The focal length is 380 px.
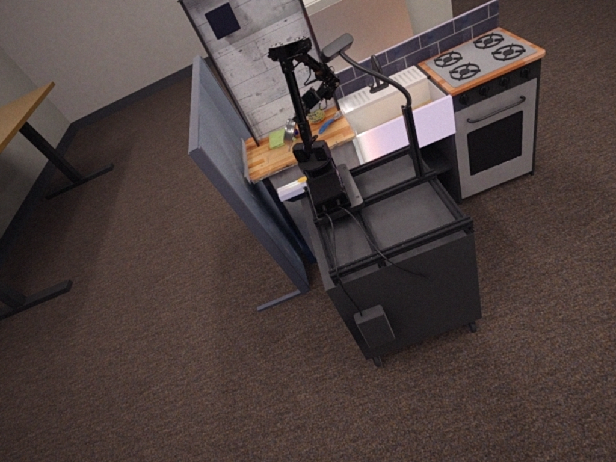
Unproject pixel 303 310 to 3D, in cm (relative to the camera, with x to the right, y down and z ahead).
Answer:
(-1.8, 31.8, 153.5)

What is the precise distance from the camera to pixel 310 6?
1792mm

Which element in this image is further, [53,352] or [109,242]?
[109,242]

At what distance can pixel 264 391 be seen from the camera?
1361mm

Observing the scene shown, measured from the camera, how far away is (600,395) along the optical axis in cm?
100.8

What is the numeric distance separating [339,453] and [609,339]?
84.3cm

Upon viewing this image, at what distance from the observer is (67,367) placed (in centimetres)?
180.7

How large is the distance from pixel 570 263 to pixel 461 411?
24.45 inches

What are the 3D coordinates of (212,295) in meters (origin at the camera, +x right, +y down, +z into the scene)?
(-0.444, 0.298, 1.777)

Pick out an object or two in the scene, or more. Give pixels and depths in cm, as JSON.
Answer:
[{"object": "oven door", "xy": [480, 151], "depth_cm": 143.7}]

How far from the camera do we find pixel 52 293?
2.208 meters

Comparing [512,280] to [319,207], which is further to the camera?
[512,280]

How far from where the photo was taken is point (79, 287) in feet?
7.259

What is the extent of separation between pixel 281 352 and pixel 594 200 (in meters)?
1.281

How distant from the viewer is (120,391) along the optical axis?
5.227 ft

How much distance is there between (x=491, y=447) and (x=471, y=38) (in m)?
1.355

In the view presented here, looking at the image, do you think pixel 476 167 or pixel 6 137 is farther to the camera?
pixel 6 137

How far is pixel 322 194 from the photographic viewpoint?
3.310 feet
